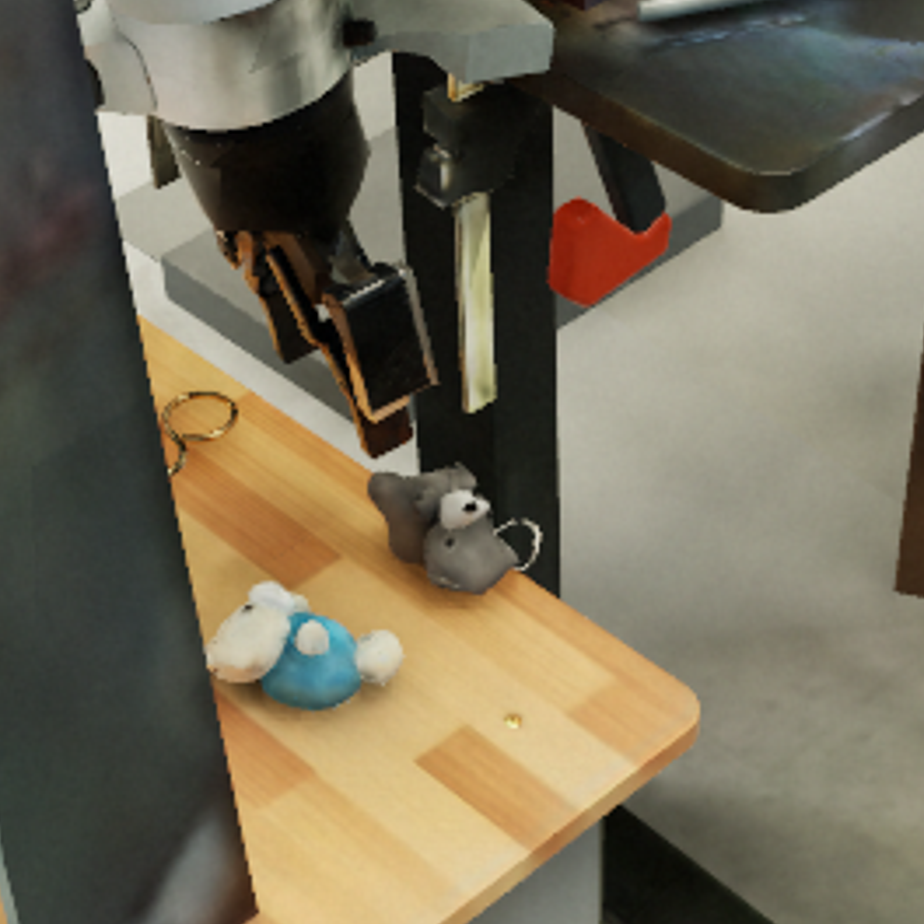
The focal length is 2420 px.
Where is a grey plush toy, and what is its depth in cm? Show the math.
Pixel: (449, 519)
Edges: (383, 472), (503, 575)
Size in the image = sqrt((503 - 383)^2 + (575 - 472)^2) = 158 px
Actual size ≈ 6.7 cm
Distance = focal length * actual size / size in the image = 2420 * 6.7 / 158 = 102.6 cm
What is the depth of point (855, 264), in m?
2.13
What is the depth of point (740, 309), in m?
2.10
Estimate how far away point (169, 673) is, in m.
0.81
